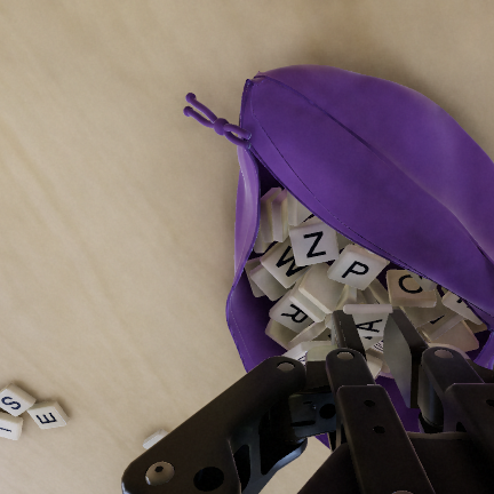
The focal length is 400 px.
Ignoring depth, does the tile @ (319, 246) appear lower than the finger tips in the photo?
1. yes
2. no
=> 2. no
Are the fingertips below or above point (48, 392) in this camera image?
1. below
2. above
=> 2. above
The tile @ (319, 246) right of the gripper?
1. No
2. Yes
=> 1. No
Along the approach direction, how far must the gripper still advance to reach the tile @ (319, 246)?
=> 0.010 metres
